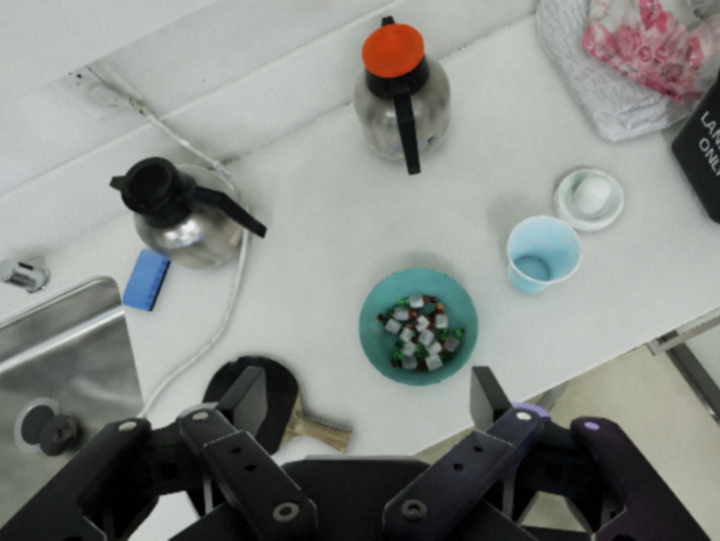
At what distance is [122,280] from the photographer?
0.793 meters

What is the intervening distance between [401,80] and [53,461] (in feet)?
3.240

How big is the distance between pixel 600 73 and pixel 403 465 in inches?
31.14

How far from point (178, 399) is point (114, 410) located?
0.283 m

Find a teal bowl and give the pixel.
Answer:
(458, 304)

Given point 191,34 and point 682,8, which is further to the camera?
point 682,8

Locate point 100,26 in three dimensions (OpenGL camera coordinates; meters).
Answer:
(-0.152, 0.144, -0.252)

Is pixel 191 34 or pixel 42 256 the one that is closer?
pixel 191 34

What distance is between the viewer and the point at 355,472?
0.103 metres

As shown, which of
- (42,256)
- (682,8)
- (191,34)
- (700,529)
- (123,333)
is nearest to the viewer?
(700,529)

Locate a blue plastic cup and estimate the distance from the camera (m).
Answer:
(543,257), 0.626 m

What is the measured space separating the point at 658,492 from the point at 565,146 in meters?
0.712

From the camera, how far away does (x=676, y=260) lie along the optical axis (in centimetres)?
59.4

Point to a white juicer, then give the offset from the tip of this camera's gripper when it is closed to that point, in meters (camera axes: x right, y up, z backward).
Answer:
[580, 203], offset (0.341, 0.152, -0.439)

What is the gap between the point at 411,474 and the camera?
102 millimetres

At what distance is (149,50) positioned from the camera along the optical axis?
1.963ft

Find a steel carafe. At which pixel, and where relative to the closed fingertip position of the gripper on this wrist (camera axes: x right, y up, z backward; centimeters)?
[195, 213], offset (-25.6, 13.6, -46.5)

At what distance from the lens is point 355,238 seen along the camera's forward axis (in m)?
0.718

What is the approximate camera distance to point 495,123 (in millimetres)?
729

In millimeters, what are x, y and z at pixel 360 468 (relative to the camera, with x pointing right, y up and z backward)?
(0, -50, -105)

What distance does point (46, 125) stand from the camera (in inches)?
25.14
